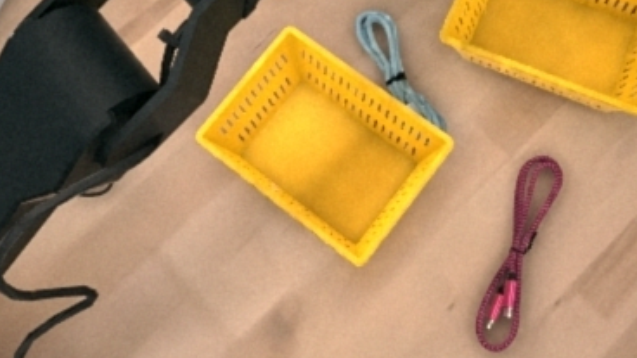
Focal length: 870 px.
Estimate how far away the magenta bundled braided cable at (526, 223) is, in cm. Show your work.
Physical size ≈ 15.0 cm
Endpoints: (488, 350), (547, 155)
Size in pixels = √((547 - 488)² + (350 - 155)²) = 204 px
Depth = focal length × physical size / size in pixels = 870 × 15.0 / 204 = 64.0 cm
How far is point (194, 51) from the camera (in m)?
0.393
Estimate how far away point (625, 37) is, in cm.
68.1
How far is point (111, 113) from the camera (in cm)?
38.6
